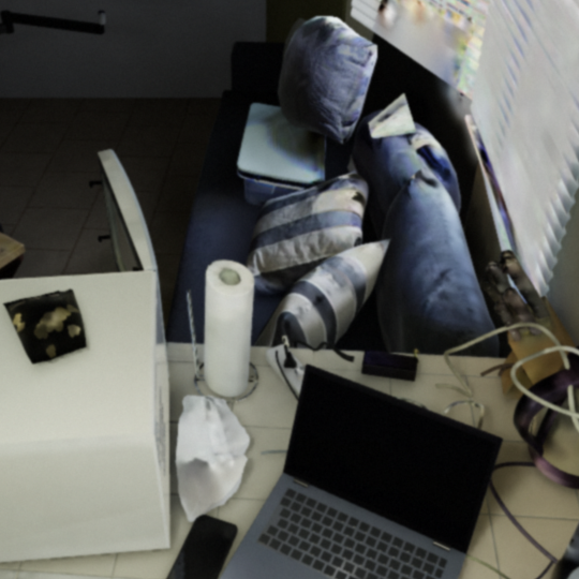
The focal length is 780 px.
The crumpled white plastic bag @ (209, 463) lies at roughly 134 cm from the camera.
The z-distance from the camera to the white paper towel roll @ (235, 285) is 134 cm.
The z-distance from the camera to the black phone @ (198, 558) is 125 cm.
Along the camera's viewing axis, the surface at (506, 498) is 137 cm out.
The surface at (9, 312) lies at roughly 122 cm from the camera.
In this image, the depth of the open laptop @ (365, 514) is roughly 132 cm.
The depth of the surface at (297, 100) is 268 cm.
